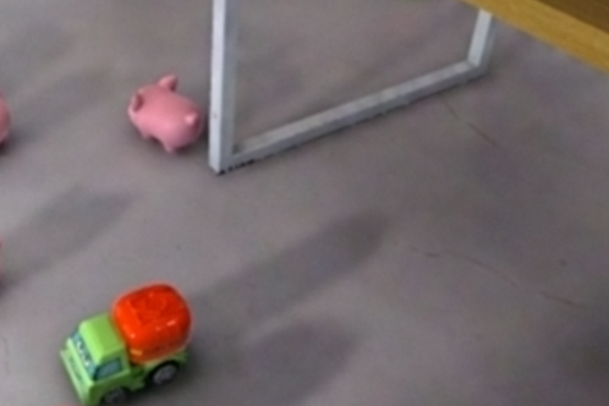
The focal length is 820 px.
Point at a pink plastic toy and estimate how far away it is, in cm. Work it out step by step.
Pixel: (166, 114)
Edge pixels: (147, 86), (186, 144)
Size in the image = √((186 − 147)² + (144 − 86)²) = 70 px
Real size ≈ 4.2 cm
Distance = focal length × real size ÷ size in the image = 820 × 4.2 ÷ 70 = 49.2 cm
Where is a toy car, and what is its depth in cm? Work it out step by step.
Pixel: (120, 354)
Edge pixels: (69, 373), (191, 319)
Size in the image = √((191 − 69)² + (373 − 319)²) = 133 px
Real size ≈ 5.6 cm
Distance = focal length × real size ÷ size in the image = 820 × 5.6 ÷ 133 = 34.5 cm
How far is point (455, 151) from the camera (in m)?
0.475
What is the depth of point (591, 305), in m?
0.379
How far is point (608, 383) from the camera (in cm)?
34.4
